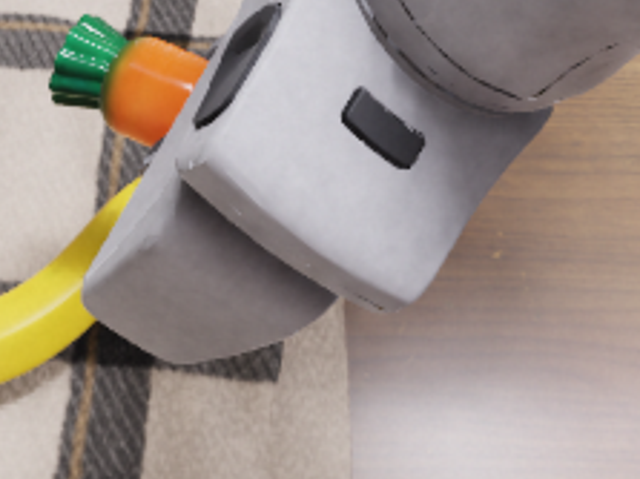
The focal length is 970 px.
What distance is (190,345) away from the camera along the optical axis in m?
0.26

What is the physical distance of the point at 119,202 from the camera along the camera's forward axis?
1.486 feet

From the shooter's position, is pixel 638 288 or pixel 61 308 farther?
pixel 638 288

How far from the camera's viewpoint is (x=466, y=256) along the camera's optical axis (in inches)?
19.77

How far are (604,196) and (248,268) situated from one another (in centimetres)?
34.1

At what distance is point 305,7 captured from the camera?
0.21 m

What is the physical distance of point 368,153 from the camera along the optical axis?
0.21 m

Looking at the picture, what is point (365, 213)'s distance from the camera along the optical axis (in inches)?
8.47

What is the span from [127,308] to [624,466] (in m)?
0.30

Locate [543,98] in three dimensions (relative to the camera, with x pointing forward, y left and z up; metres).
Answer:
(0.221, -0.051, 0.032)

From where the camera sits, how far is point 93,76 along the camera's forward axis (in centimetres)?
34.5

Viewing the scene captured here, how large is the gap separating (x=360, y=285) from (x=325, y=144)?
3.3cm

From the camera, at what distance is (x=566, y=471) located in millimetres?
460

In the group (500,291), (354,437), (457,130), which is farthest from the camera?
(500,291)

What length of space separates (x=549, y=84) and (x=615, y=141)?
349 mm

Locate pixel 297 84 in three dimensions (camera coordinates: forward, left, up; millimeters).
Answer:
(206, 5, 33)
